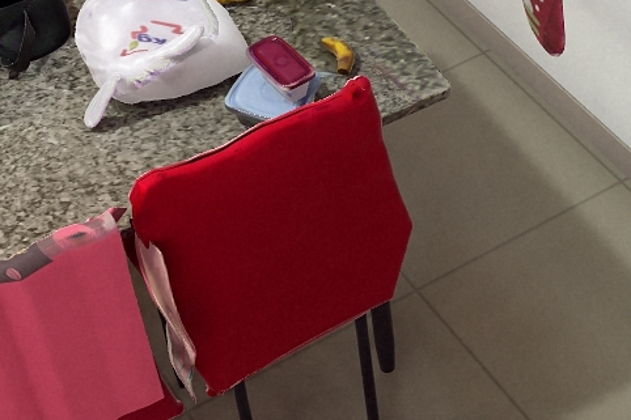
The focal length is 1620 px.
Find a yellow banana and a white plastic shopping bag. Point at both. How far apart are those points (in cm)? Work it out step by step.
Yellow banana: pixel (342, 54), depth ~ 256.8 cm
White plastic shopping bag: pixel (118, 43), depth ~ 251.2 cm
Gap in the image plane ~ 34.4 cm
Depth gap = 256.8 - 251.2 = 5.6 cm
Total distance = sqrt(gap in the image plane**2 + depth gap**2) = sqrt(34.4**2 + 5.6**2) = 34.9 cm
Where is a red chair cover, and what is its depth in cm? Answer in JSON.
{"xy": [325, 195], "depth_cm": 234.8}
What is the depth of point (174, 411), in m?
2.46
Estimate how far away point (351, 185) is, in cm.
236.6
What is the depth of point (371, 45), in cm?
262.2
